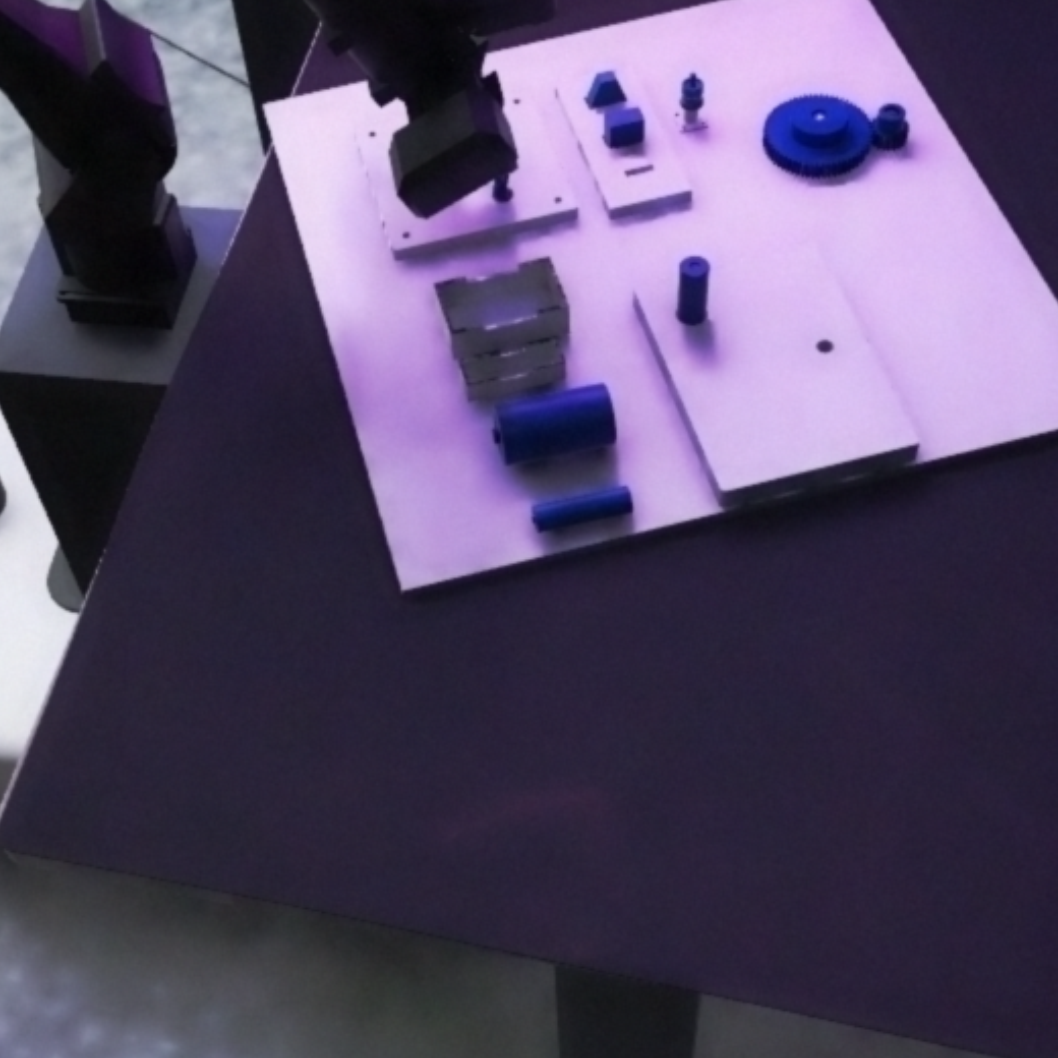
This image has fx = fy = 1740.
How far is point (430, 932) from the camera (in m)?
0.771
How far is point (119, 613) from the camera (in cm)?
88.1
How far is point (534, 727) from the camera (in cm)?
82.5
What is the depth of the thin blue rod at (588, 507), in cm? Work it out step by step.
Real size ≈ 5.2 cm
Opposite edges: (531, 520), (632, 498)
Apparent size = √((632 - 531)² + (520 - 498)²) = 103 px
Depth = focal length × real size / apparent size = 1740 × 5.2 / 103 = 87.8 cm
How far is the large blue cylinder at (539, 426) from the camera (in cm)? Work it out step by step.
Real size ≈ 6.3 cm
Opposite edges: (492, 436), (614, 412)
Apparent size = √((614 - 492)² + (436 - 412)²) = 124 px
Depth = focal length × real size / apparent size = 1740 × 6.3 / 124 = 88.4 cm
